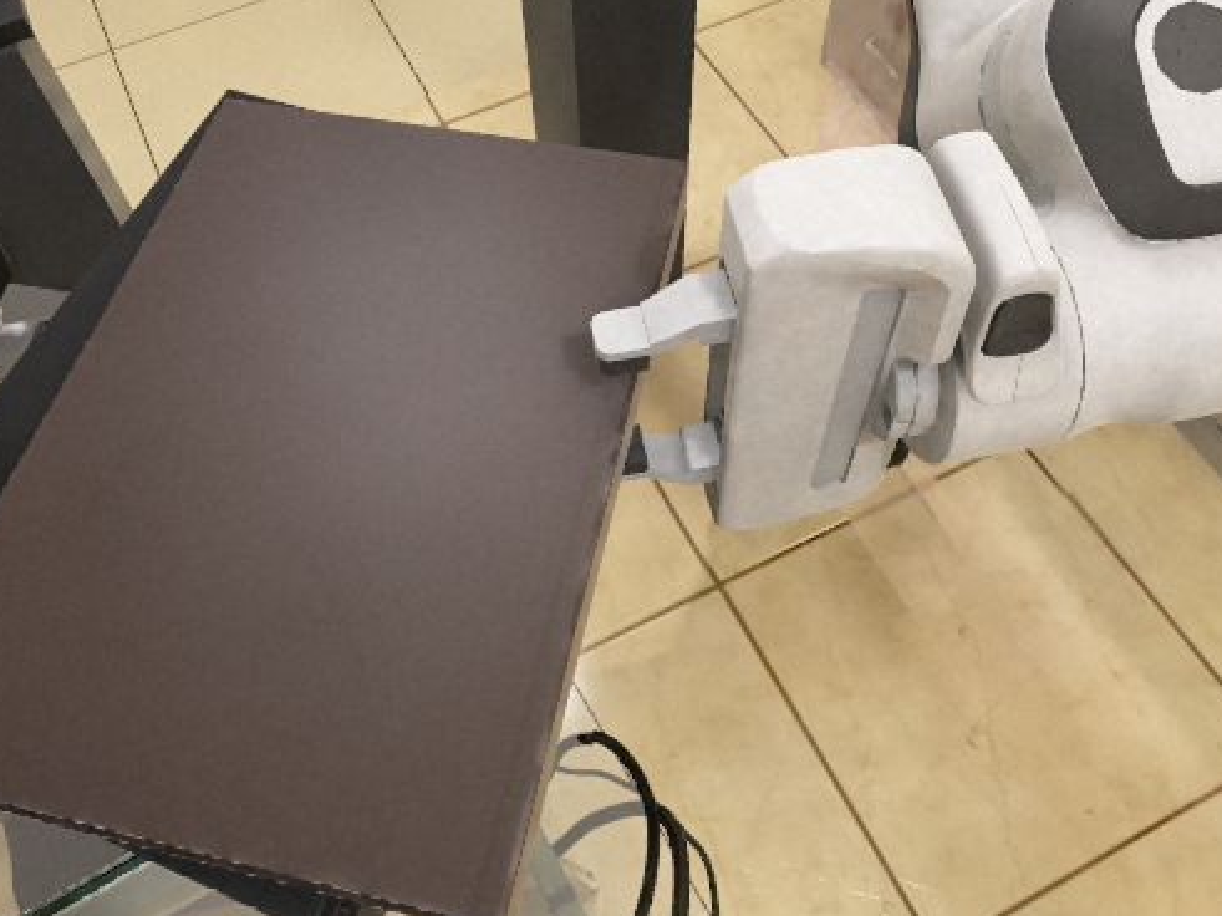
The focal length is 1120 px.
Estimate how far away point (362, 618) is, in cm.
37.2
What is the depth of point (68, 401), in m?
0.424
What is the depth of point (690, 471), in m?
0.461
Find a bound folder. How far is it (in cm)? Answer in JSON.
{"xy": [257, 606], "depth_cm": 37.6}
